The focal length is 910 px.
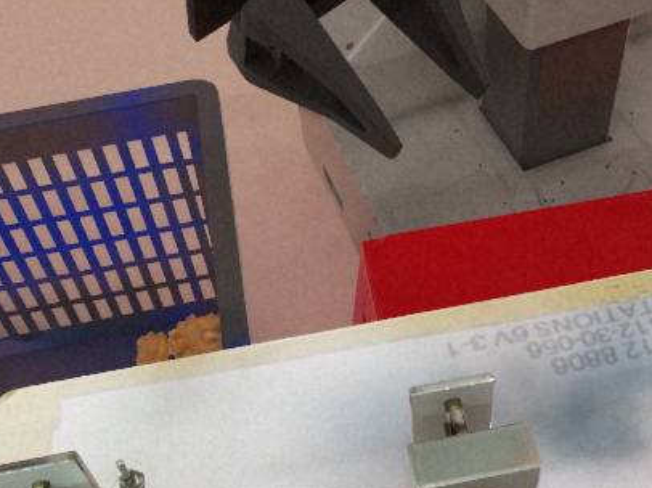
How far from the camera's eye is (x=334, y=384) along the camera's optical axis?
299 mm

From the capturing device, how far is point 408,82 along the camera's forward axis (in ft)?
3.694

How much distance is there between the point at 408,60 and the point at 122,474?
0.886 m

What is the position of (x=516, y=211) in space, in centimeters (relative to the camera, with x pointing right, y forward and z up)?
(22.1, 105.3, 3.9)

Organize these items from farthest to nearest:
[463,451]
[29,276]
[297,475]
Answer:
[29,276], [297,475], [463,451]

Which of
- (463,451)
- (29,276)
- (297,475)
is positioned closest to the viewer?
(463,451)

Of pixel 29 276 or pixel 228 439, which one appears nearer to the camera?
pixel 228 439

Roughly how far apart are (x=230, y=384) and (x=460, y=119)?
0.899 m

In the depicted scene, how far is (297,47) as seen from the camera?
329 millimetres

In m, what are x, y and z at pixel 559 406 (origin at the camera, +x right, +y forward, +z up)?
(0.073, 0.287, -0.051)

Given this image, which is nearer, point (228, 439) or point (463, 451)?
point (463, 451)

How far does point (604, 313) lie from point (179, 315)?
101.2 cm

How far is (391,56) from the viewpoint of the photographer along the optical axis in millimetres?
1084

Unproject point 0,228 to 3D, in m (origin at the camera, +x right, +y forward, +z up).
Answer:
(-0.389, 1.093, 0.019)

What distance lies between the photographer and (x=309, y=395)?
0.298 meters

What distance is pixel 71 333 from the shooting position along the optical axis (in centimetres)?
126.2

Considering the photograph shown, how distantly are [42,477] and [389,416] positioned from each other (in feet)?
0.387

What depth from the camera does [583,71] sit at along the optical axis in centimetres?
99.3

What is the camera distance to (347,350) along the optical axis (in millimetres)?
306

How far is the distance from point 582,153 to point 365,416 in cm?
87.8

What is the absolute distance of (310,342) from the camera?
31.0 centimetres

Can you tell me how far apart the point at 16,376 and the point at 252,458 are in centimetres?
105.2
